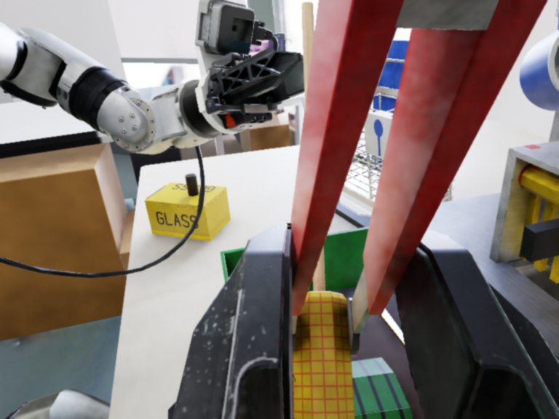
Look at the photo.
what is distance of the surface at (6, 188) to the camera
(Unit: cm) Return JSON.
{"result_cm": 132.5}
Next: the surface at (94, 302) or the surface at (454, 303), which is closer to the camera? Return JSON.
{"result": "surface at (454, 303)"}
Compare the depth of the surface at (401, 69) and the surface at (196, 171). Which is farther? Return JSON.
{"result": "surface at (196, 171)"}
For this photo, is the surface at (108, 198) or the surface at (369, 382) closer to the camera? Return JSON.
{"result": "surface at (369, 382)"}
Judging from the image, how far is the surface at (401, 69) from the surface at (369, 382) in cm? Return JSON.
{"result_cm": 40.1}
